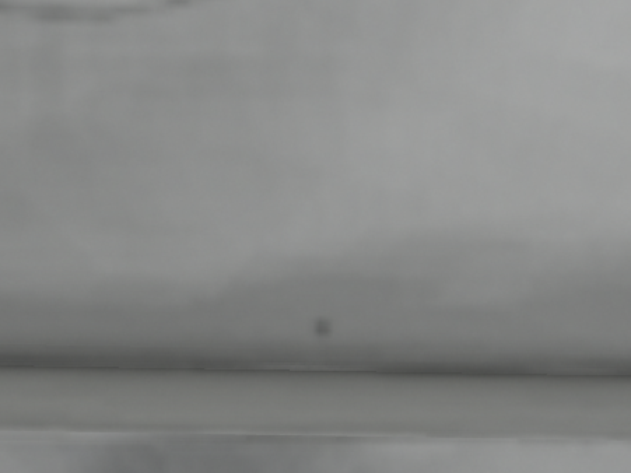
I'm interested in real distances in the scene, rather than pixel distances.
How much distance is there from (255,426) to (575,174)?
0.115 feet

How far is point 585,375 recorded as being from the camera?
0.108m

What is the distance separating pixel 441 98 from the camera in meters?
0.102

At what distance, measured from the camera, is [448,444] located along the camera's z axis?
0.314 ft

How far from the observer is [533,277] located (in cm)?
10.7

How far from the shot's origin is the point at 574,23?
0.100 m

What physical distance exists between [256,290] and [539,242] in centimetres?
2.5

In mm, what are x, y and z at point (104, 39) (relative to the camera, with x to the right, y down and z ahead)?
(-17, -16, 98)

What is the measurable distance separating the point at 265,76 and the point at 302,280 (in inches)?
0.72

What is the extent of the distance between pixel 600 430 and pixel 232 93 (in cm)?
4.1

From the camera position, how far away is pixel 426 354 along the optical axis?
0.108m

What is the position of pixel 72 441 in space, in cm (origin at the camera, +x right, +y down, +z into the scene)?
(-1.9, 1.6, 9.4)

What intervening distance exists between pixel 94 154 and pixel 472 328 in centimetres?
3.7

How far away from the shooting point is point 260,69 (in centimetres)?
10.0

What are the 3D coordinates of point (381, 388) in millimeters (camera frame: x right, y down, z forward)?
(6, 13, 104)

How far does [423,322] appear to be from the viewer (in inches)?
4.23

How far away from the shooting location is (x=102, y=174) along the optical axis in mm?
101
